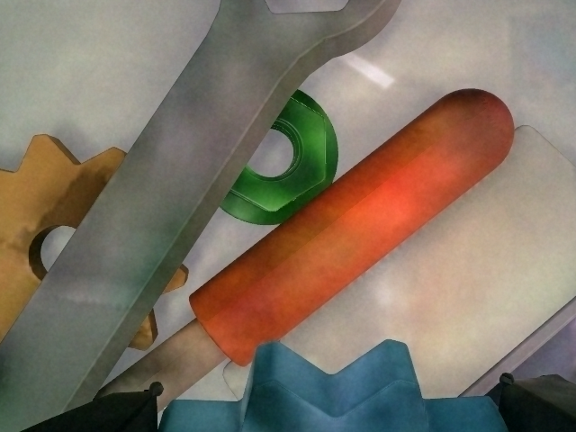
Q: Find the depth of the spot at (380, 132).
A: 14.8cm.
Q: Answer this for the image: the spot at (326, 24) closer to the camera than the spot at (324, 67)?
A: Yes.
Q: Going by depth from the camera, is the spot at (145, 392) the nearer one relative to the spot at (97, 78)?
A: Yes.
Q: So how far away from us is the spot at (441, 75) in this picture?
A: 14.9cm.
